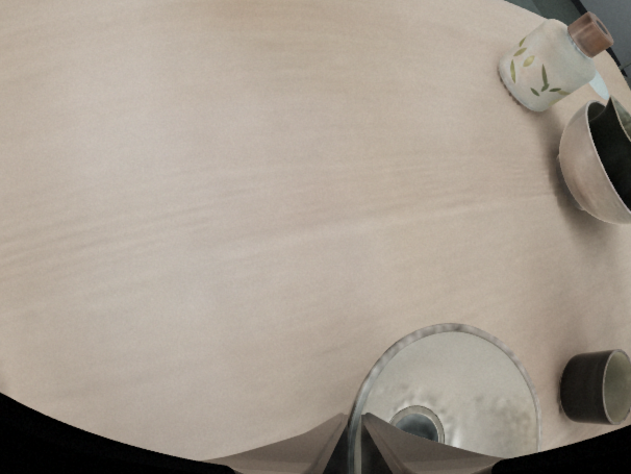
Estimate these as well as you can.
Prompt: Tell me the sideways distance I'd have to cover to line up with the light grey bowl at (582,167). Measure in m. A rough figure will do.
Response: 0.18 m right

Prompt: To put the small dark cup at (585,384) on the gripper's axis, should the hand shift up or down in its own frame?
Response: down

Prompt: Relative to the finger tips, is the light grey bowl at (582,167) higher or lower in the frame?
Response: higher

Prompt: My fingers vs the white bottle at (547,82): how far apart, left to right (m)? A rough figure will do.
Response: 0.17 m right

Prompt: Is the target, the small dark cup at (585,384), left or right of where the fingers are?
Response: right

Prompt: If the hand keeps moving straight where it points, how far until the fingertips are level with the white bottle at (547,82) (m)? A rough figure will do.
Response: 0.25 m

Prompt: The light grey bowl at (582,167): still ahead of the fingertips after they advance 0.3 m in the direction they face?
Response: no

